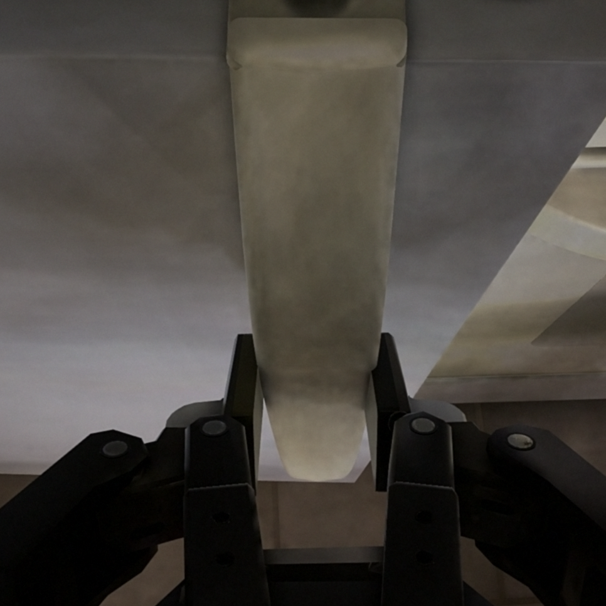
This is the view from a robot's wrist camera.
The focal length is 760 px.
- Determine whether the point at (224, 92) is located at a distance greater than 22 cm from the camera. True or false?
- false
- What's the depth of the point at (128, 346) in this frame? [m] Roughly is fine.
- I'd estimate 0.31 m.
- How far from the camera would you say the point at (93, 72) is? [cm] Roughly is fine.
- It's roughly 12 cm from the lens.
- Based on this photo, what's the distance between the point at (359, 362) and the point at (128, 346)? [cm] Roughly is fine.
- About 16 cm, straight-line.
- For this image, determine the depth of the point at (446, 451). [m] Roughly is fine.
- 0.14 m or so.
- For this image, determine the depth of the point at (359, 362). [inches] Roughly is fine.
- The point at (359, 362) sits about 7 in away.
